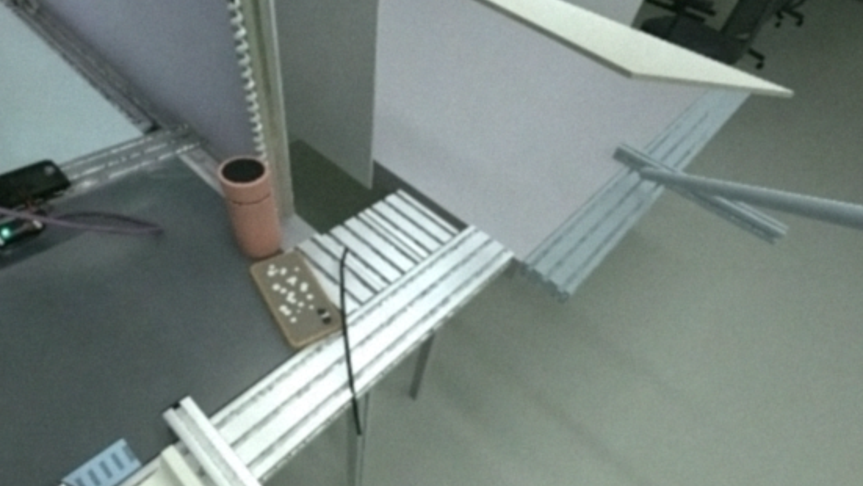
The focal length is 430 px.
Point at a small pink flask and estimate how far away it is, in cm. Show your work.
Position in the image: (260, 217)
Opposite edges: (239, 156), (267, 255)
Size in pixels = √((267 - 239)² + (255 - 156)²) = 103 px
Physical size ≈ 14.0 cm
Distance = focal length × physical size / size in pixels = 430 × 14.0 / 103 = 58.4 cm
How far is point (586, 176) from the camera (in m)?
0.864
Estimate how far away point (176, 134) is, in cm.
77.0
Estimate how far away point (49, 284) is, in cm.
54.8
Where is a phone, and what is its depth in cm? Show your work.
Position in the image: (307, 311)
Opposite edges: (271, 311), (319, 285)
Size in pixels = √((319 - 271)² + (311 - 285)²) = 55 px
Physical size ≈ 7.2 cm
Distance = focal length × physical size / size in pixels = 430 × 7.2 / 55 = 56.3 cm
